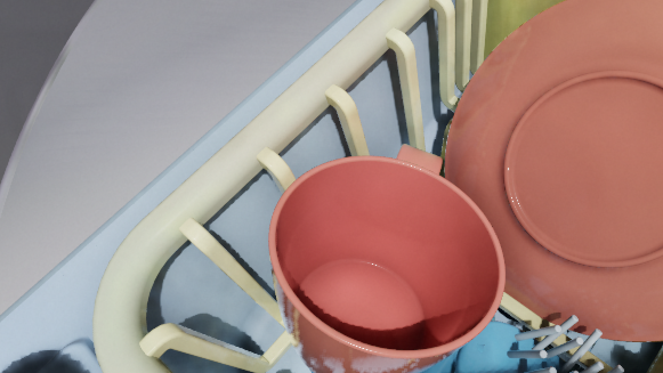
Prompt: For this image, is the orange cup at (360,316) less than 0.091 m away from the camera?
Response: No.

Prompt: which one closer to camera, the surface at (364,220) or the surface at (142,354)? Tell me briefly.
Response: The surface at (142,354), by the look of it.

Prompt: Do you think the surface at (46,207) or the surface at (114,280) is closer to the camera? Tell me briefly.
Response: The surface at (114,280) is nearer.

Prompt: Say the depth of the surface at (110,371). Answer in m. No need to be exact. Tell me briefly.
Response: Maybe 0.10 m.

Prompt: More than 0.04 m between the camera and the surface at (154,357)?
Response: Yes.

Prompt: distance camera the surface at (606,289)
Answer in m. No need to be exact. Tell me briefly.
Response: Maybe 0.13 m.

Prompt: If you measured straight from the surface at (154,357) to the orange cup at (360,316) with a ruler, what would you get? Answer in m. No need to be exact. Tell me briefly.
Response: Somewhere around 0.06 m.

